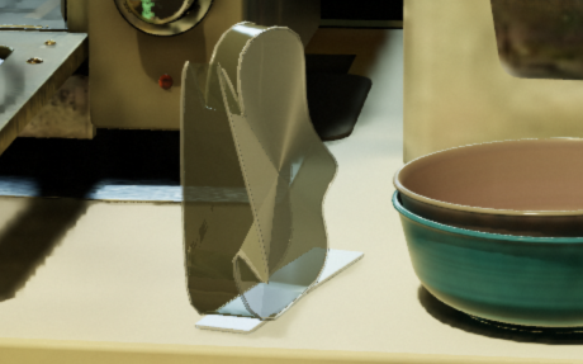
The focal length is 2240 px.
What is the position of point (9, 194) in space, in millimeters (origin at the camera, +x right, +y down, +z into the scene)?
(-124, 6, 990)

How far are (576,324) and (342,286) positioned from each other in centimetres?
10.9

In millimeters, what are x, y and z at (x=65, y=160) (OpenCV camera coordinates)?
(-106, -10, 1053)

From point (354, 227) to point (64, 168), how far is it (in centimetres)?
16.8

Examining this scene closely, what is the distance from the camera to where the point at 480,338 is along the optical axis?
789mm

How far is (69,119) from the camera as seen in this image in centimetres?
99.1

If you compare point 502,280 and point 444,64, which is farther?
point 444,64

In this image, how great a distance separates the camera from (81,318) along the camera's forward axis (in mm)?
816

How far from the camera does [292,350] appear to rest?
30.66 inches

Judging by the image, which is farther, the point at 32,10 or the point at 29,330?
the point at 32,10

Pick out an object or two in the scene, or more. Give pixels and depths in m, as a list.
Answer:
- pink bowl (545, 185): 0.866 m
- teal bowl (515, 277): 0.769 m

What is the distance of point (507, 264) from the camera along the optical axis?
2.519 feet

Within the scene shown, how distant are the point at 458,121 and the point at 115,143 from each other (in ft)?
0.732

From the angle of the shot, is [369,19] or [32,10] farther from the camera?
[369,19]

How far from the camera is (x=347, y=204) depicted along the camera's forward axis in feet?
3.196

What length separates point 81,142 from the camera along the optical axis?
108.9 cm

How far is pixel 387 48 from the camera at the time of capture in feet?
4.384

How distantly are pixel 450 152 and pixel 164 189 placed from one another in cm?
18.4
